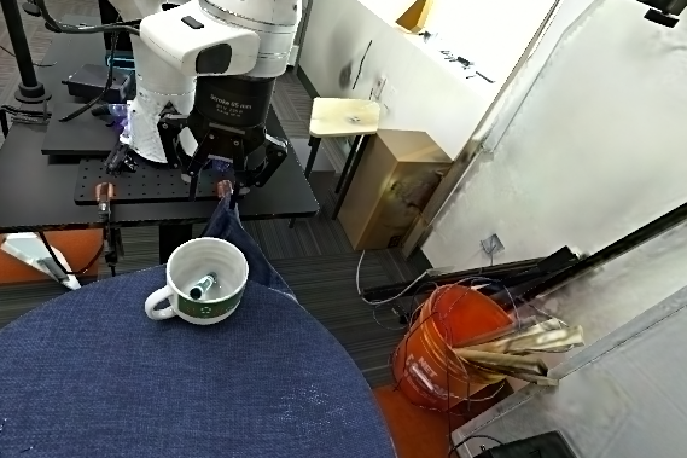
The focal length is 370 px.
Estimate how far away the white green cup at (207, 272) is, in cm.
54.5
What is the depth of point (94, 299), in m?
0.564
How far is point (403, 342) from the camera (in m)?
1.338
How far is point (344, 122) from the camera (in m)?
1.544
